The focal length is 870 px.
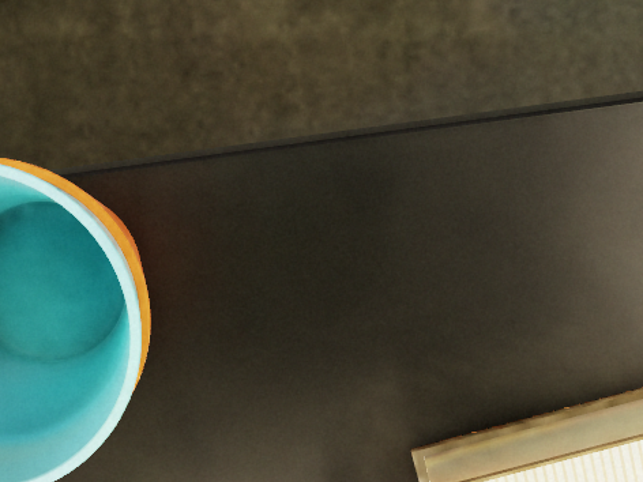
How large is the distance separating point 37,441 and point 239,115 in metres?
0.821

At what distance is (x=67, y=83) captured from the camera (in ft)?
3.247

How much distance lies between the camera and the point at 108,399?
8.12 inches

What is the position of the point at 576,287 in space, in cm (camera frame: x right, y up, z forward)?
(8.8, -1.7, 30.7)

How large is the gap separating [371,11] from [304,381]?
0.777 m

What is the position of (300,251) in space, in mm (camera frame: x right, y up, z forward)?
(-8, -4, 297)

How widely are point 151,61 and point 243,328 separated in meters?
0.755

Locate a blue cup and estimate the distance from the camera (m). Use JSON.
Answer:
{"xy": [11, 287], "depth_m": 0.267}

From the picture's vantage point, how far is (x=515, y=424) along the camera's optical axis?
1.007 feet

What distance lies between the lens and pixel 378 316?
30.2cm

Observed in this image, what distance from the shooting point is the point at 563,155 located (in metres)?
0.302

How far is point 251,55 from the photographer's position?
1.005 m

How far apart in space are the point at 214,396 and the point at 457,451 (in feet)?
0.285

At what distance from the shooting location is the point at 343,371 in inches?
11.92

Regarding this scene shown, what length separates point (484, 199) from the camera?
301mm
